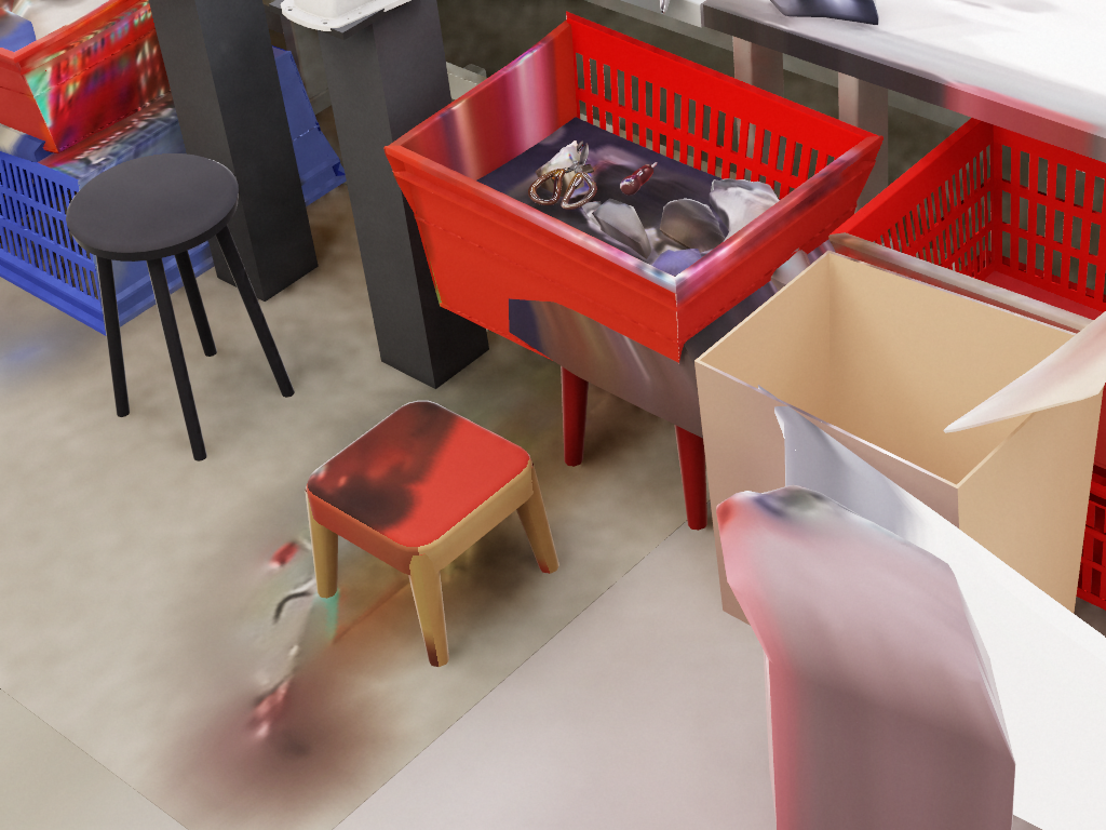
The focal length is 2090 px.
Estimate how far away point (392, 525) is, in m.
3.108
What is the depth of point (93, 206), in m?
3.480
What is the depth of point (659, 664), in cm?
316.1
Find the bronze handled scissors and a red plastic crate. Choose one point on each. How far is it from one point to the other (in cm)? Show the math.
Bronze handled scissors: at (577, 181), depth ≈ 335.2 cm
Red plastic crate: at (463, 236), depth ≈ 327.0 cm
Difference in the image plane ≈ 20.2 cm
Depth difference = 335.2 - 327.0 = 8.2 cm
Straight-line distance = √(difference in the image plane² + depth difference²) = √(20.2² + 8.2²) = 21.8 cm
